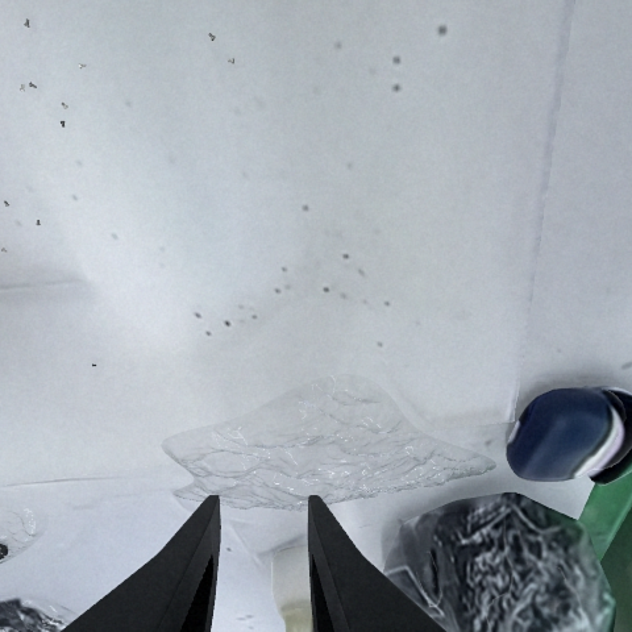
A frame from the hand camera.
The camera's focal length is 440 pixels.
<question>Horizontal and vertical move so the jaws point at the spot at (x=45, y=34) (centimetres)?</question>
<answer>left: 5.5; up: 12.4</answer>
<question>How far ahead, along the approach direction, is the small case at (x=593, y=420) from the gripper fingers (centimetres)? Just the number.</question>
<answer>7.9</answer>
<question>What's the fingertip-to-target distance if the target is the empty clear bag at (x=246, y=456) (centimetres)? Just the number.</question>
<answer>7.7</answer>
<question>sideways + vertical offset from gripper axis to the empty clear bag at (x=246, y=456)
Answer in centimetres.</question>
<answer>left: 1.0; down: 3.2</answer>
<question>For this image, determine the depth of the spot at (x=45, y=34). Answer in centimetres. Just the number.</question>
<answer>11.1</answer>
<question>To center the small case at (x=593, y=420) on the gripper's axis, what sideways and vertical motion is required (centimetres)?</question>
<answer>right: 15.1; down: 2.0</answer>
